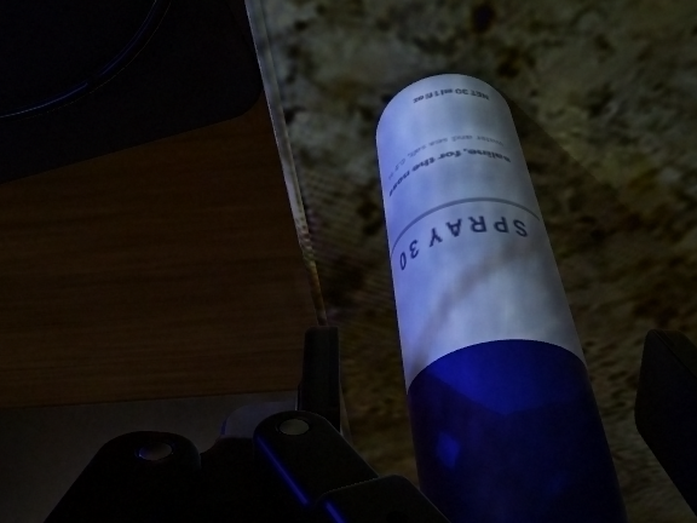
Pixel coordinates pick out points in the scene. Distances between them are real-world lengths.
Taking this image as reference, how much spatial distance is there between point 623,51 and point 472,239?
73 mm

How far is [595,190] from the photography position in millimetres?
239

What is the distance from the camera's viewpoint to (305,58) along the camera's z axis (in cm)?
20.3

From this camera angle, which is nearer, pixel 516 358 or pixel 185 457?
pixel 185 457

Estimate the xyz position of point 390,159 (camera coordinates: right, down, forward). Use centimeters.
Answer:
(1.0, -2.5, 19.9)

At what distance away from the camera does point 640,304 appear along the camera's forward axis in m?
0.28

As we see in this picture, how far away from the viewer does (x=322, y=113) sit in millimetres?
216

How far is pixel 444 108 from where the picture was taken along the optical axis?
0.20m

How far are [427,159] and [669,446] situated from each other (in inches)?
3.10

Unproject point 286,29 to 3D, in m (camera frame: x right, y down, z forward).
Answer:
(-0.015, -0.056, 0.197)

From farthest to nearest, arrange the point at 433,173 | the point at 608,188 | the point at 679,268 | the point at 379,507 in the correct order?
the point at 679,268 → the point at 608,188 → the point at 433,173 → the point at 379,507

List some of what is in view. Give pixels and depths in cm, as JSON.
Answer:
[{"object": "blue capped small bottle", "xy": [453, 283], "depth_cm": 16.2}]

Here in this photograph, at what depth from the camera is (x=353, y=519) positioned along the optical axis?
0.09m

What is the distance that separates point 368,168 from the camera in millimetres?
231

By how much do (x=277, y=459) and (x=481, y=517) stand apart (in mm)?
41

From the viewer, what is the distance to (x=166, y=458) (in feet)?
0.36

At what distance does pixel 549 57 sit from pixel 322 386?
0.11m

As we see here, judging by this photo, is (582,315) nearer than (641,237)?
No
